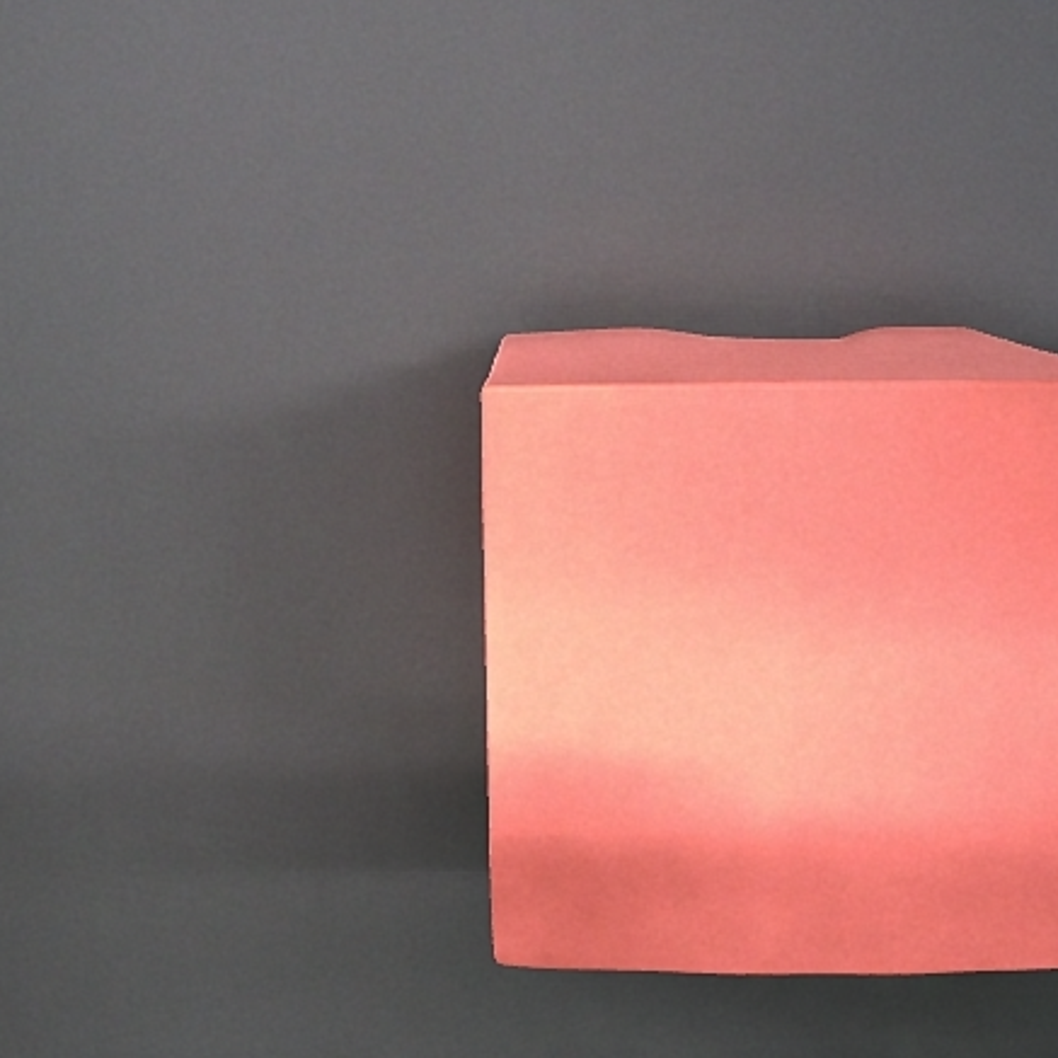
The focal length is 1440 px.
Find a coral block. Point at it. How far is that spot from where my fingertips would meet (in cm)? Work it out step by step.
Where the fingertips would meet: pixel (732, 965), depth: about 9.2 cm
Coral block: pixel (819, 584), depth: about 14.1 cm
Forward = object depth - fingertip depth = 14.1 - 9.2 = 4.9 cm
Right of the fingertips: about 1.5 cm
Down from the fingertips: about -2.1 cm
Straight-line distance = sqrt(forward^2 + right^2 + down^2) = sqrt(4.9^2 + 1.5^2 + (-2.1)^2) = 5.5 cm
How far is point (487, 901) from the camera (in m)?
0.207
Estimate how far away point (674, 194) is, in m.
0.189
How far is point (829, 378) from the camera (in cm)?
13.9
